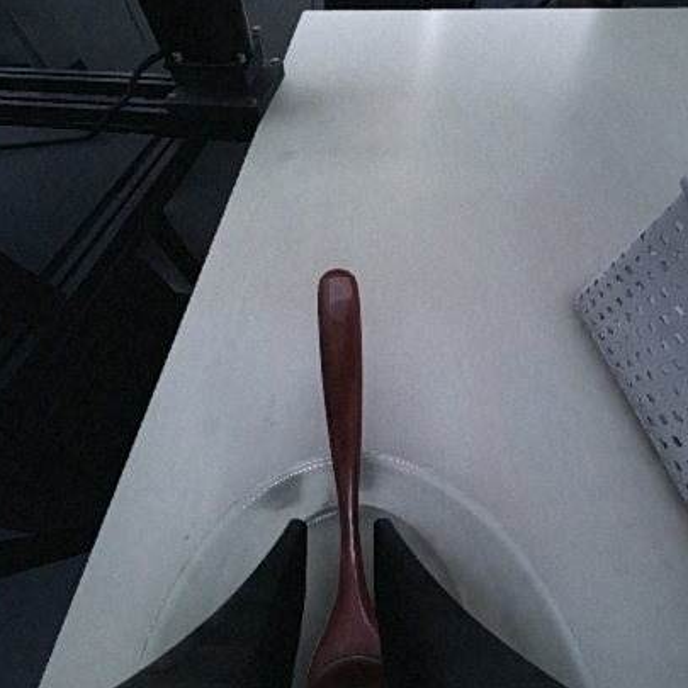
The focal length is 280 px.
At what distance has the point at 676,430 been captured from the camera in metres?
0.15

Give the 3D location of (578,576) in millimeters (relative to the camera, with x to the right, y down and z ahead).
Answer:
(105, 101, 145)

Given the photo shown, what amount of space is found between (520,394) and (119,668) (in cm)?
22.7

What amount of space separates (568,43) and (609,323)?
509 millimetres

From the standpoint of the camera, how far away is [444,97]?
1.025 ft

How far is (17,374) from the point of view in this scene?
0.707ft

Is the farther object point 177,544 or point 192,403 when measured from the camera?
point 192,403

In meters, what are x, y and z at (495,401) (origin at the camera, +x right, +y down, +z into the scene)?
(0.089, 0.030, 0.174)

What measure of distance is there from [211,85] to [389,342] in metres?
0.35

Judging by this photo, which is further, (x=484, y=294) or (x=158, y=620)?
(x=484, y=294)

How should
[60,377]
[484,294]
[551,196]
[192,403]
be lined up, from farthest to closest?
[60,377] > [551,196] > [484,294] > [192,403]

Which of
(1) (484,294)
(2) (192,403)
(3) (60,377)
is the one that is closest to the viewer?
(2) (192,403)

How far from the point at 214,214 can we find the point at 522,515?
4.893 feet

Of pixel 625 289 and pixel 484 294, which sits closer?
pixel 625 289

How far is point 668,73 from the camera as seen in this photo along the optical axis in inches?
13.01

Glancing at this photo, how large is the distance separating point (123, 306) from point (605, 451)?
2.030ft

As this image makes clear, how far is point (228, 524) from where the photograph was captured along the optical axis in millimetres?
103

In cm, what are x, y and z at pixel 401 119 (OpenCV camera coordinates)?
(6.6, -26.1, 29.4)

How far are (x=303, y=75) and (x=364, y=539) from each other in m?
0.50

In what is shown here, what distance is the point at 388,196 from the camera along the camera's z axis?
0.24m

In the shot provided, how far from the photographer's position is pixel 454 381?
0.587 feet

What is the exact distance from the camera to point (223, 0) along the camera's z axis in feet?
0.73

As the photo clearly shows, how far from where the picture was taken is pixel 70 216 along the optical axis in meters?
0.27
